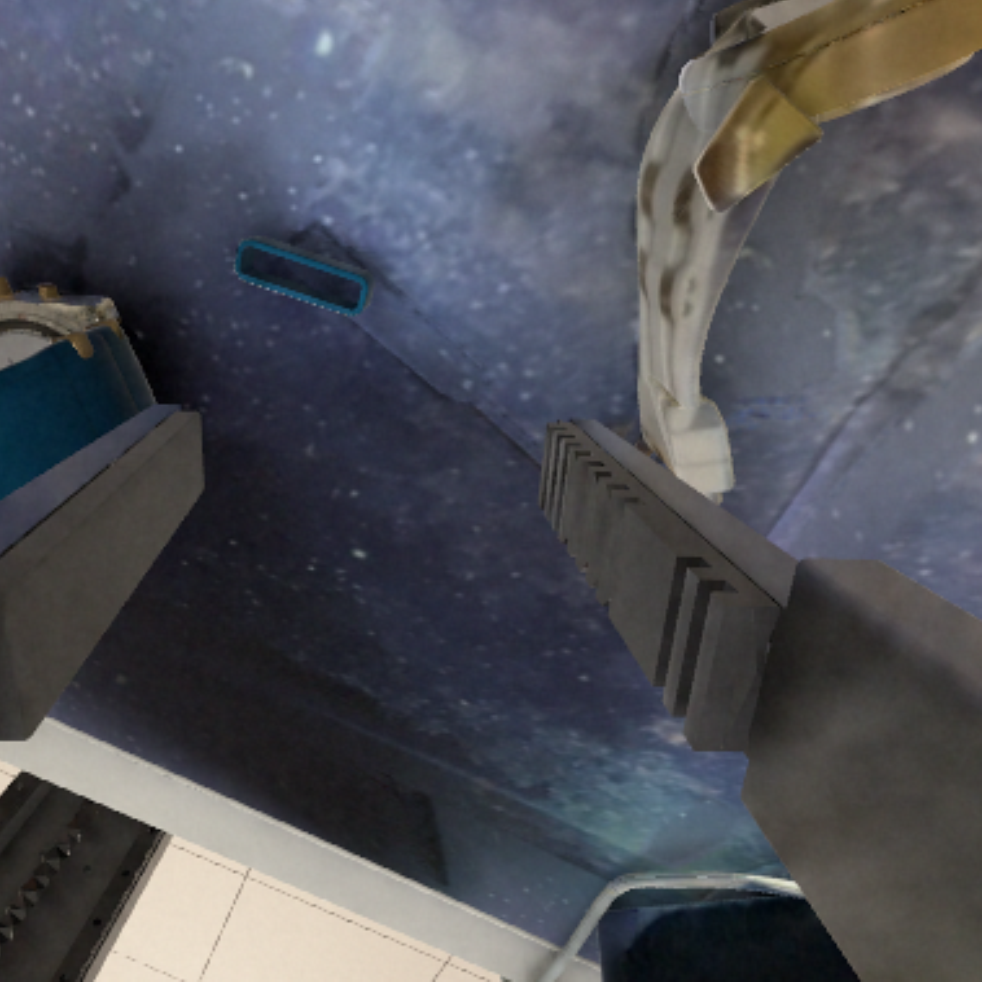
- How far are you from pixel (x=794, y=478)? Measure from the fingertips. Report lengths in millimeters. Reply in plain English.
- The separation between the fingertips and pixel (x=794, y=478) measures 115 millimeters.
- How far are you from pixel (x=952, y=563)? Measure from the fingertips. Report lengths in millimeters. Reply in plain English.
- The separation between the fingertips and pixel (x=952, y=563) measures 151 millimeters.
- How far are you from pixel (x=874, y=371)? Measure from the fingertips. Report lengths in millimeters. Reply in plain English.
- The separation between the fingertips and pixel (x=874, y=371) measures 120 millimeters.
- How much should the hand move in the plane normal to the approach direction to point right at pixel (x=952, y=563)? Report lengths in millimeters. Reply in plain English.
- The sideways and vertical offset from the gripper's axis to pixel (x=952, y=563) is 135 millimeters to the right and 43 millimeters down.
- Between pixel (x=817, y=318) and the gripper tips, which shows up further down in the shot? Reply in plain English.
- In the shot, the gripper tips appear further down.
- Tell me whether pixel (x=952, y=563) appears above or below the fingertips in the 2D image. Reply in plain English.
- In the 2D image, pixel (x=952, y=563) is below the fingertips.
